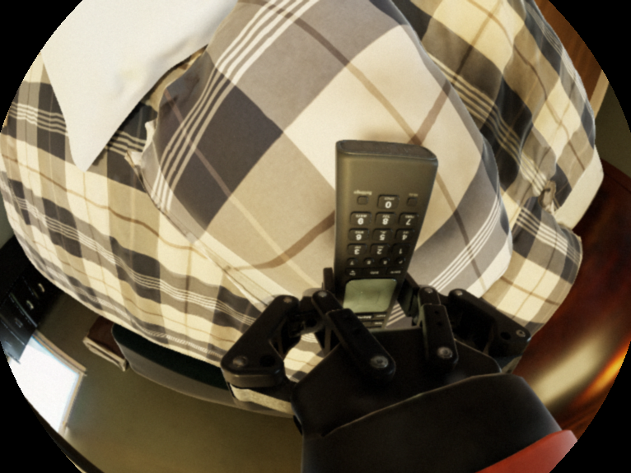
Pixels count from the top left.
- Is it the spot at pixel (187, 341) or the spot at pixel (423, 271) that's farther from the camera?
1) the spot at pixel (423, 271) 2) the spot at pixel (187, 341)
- 2
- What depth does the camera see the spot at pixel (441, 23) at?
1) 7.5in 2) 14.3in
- 1
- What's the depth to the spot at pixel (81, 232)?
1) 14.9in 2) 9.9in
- 1
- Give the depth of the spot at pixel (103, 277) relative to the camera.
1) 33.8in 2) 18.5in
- 2
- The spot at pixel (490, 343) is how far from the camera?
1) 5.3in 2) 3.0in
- 2
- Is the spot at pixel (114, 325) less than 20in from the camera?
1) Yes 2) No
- 2
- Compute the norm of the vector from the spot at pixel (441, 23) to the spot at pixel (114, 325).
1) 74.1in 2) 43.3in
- 1
